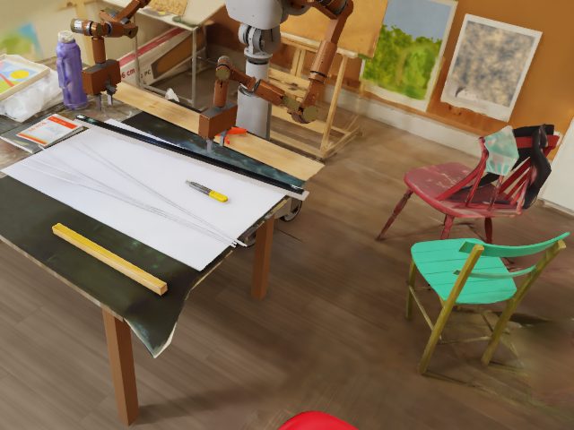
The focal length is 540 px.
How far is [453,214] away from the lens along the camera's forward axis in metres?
2.415

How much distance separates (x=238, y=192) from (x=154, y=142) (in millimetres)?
422

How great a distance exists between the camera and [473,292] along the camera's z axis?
79.71 inches

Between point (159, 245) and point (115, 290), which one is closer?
point (115, 290)

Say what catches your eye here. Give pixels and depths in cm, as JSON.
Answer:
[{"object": "black table mat", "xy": [17, 216], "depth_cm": 162.6}, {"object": "large white board", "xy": [136, 159], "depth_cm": 194.1}, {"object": "purple thermos flask", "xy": [72, 96], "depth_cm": 215.9}, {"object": "red wooden chair", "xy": [441, 197], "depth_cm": 245.4}, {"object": "green chair", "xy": [479, 280], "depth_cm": 207.9}, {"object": "long light wooden plank", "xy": [282, 161], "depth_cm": 203.0}]

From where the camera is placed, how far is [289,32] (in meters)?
3.258

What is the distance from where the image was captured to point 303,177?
6.412 feet

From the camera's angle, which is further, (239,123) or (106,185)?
(239,123)

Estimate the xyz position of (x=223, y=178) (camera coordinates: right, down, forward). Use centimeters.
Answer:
(-22.4, -12.9, 190.0)

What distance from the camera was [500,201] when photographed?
251.8 cm

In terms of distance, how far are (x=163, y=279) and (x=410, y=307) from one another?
130.5 centimetres

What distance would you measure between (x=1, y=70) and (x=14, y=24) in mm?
1100

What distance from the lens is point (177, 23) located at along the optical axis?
10.707ft

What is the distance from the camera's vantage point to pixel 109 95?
6.697 feet

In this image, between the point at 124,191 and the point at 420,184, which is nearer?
the point at 124,191

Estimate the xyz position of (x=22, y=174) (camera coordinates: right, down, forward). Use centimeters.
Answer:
(-88.7, -13.7, 179.9)

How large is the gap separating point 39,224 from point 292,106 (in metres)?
0.895

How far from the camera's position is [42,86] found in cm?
215.8
